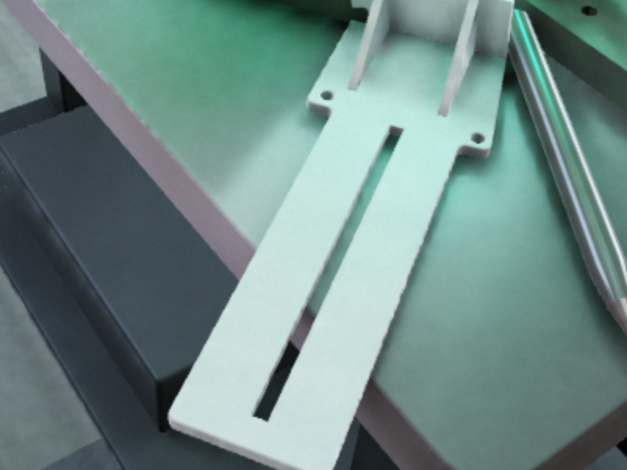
Distance of the pen at (587, 211) relative to the point at (179, 128)? Reply in plain English. -> I'd say 12.4 centimetres.
Distance of the white bracket at (416, 91) relative to the point at (286, 250)? Reply in plain English. -> I'd say 8.0 centimetres.
Distance of the point at (599, 47) relative to the point at (482, 44)? Reply in plain English. -> I'd say 3.7 centimetres.
Distance of the point at (64, 336) relative to the point at (274, 292)? Reply in plain English. -> I'd say 87.3 centimetres.
what depth is the point at (274, 292) at
Reply in plain English. -> I'd estimate 25.6 centimetres.
Compute the depth of the white bracket at (416, 91) in camera coordinates. Reply in plain English. -> 31.3 centimetres, roughly.
Of the pen at (587, 211) and the point at (599, 47), which has the smaller depth? Reply in plain English. -> I'd say the pen at (587, 211).
Tell me the distance from the viewpoint to the point at (482, 44). Reply in plain English. -> Approximately 32.5 centimetres.
